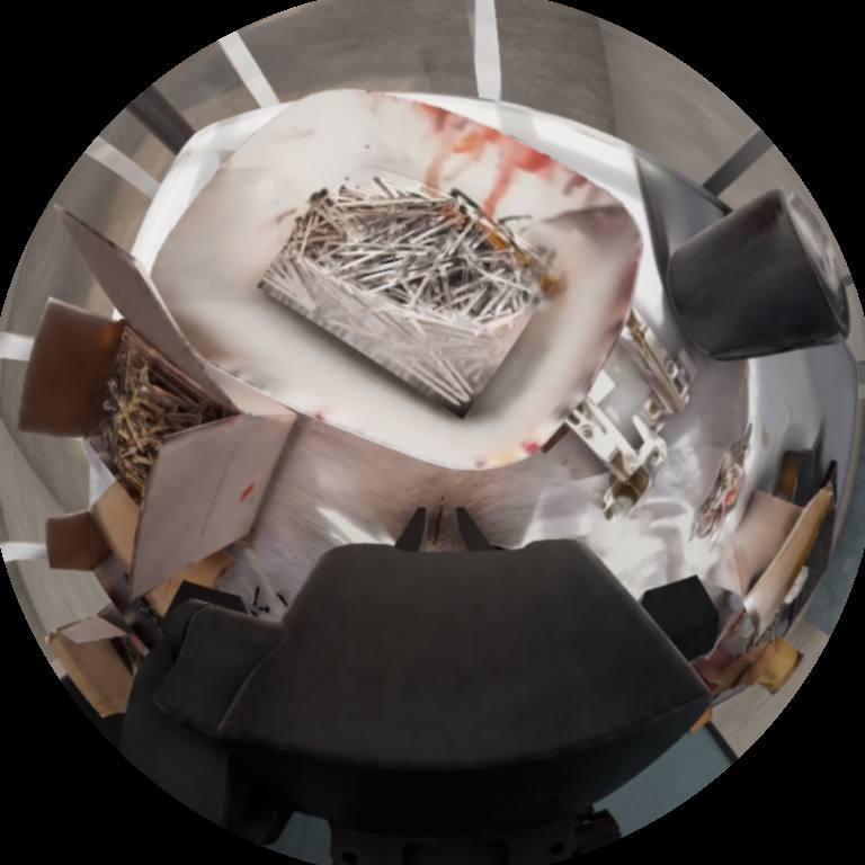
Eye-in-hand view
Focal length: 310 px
Lateral offset direction of the metal hinge at pixel (640, 473) relative to the TCP: left or right?
right
Measure the gap from the fingertips to the silver nails at pixel (392, 261).
12.8 centimetres
Where is the spot at (513, 498) left-right relative to the gripper fingers, and how far?
right 3.9 centimetres
Tell the distance of the fingers tips to the spot at (270, 170).
19.6 centimetres
